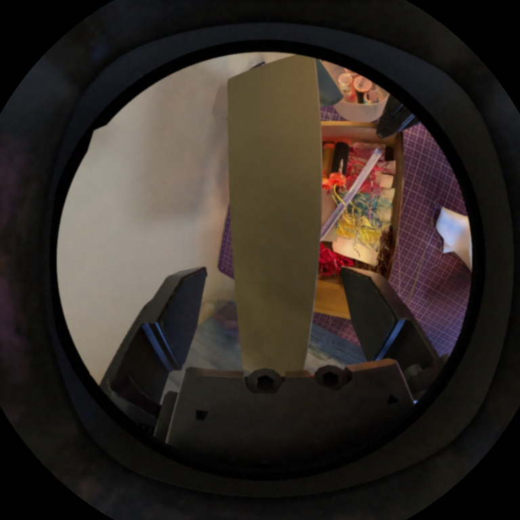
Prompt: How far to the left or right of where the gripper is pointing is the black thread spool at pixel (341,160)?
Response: right 7.7 centimetres

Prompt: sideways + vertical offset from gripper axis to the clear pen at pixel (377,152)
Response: right 11.4 centimetres, up 7.2 centimetres

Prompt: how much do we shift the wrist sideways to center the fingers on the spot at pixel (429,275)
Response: right 21.0 centimetres

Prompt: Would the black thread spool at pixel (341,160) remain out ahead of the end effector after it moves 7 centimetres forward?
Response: yes

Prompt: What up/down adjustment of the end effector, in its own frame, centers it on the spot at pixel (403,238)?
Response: down 2.3 centimetres

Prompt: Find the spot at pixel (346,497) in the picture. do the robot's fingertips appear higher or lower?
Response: higher

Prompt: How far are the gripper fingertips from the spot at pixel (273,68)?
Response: 10.7 centimetres

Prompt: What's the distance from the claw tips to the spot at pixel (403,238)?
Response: 20.0 centimetres

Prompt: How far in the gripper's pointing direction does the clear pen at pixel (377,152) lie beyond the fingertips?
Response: 11.6 centimetres

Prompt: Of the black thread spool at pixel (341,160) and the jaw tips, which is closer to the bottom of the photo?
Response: the jaw tips

